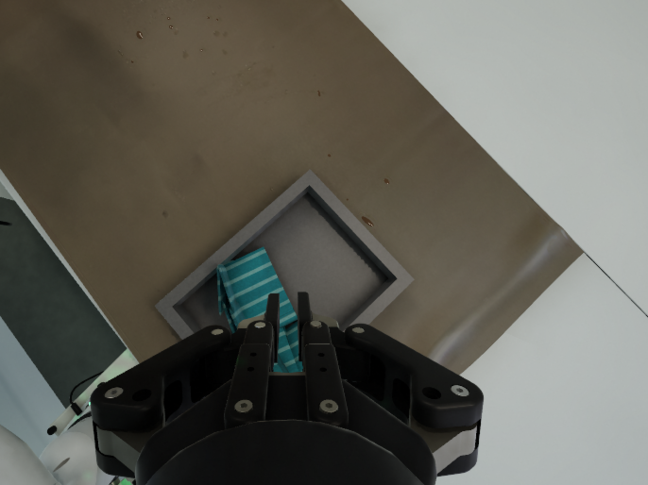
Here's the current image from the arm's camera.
Depth estimate for the point at x=505, y=460, please. 73.5 centimetres
Check whether the distance from the camera to the point at x=537, y=188 exceeds 200 centimetres. Reply YES or NO. NO
Tell me the distance from the viewpoint to the point at x=614, y=145. 81.7 centimetres
Range to the point at x=321, y=460? 7.1 centimetres
Camera distance of the point at x=348, y=130? 75.5 centimetres
